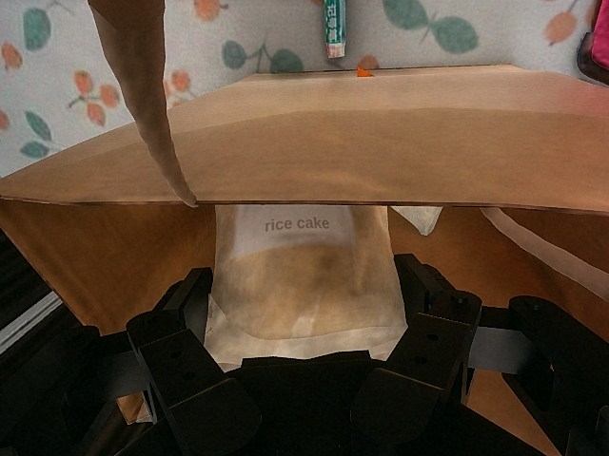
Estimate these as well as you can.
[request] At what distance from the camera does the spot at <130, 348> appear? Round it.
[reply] 10 cm
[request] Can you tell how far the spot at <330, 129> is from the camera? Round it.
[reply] 12 cm
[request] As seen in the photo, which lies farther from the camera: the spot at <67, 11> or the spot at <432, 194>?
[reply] the spot at <67, 11>
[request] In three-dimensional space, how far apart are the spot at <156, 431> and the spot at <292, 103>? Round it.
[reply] 14 cm
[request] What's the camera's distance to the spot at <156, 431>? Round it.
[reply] 7 cm
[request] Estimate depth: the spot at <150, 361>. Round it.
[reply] 8 cm
